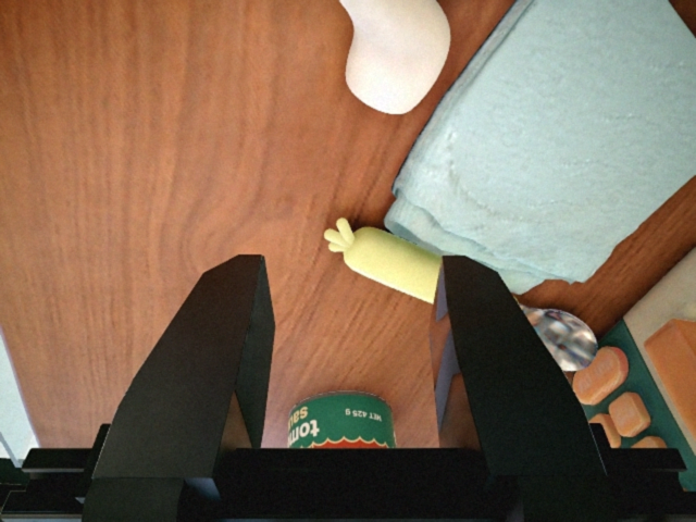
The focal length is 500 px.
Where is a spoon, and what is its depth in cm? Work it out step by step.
Position in the image: (406, 265)
Endpoints: (373, 279), (392, 234)
Apparent size = √((392 − 373)² + (279 − 234)²) = 49 px
True size ≈ 2.0 cm
Depth = focal length × true size / apparent size = 500 × 2.0 / 49 = 20.4 cm
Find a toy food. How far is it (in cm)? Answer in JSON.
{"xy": [401, 50], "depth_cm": 12.7}
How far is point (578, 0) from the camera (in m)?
0.138
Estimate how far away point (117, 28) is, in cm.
14.3
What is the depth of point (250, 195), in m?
0.189
